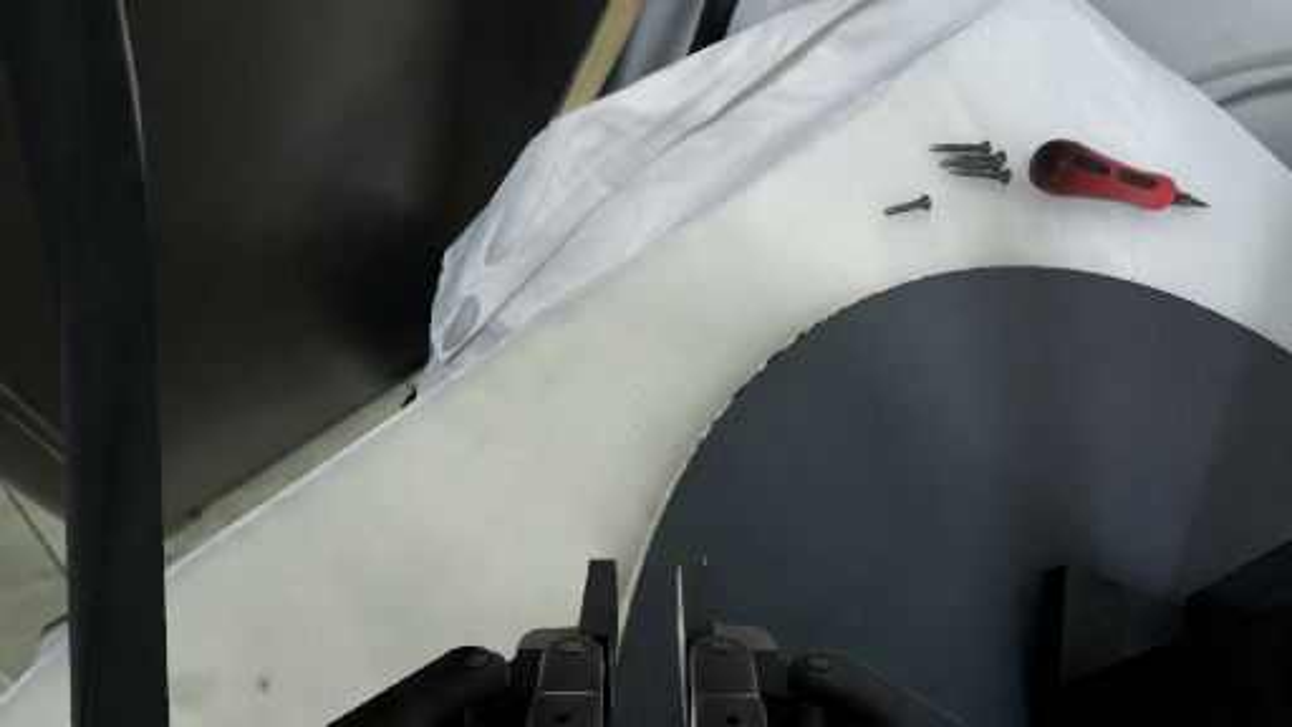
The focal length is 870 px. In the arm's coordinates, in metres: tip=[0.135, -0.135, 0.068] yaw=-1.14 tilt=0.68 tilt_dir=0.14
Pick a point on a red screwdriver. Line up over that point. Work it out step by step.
Red screwdriver: at (1051, 172)
Going straight down, the gripper lands at: (586, 645)
Offset right in the image ≈ 0.216 m
Offset up in the image ≈ 0.221 m
Image right, in the arm's axes = (cos(yaw), sin(yaw)) = (cos(-1.14), sin(-1.14)) = (0.418, -0.909)
Image up, in the arm's axes = (-sin(yaw), cos(yaw)) = (0.909, 0.418)
Move = offset right × image right + offset up × image up = 0.216 × (0.418, -0.909) + 0.221 × (0.909, 0.418) = (0.291, -0.104) m
New position = tip + move = (0.135, -0.135) + (0.291, -0.104) = (0.426, -0.239) m
Distance to move = √(0.291² + (-0.104)²) = 0.309 m
Lined up to begin with (within 0.02 m)? 0.309 ≥ 0.02, so no
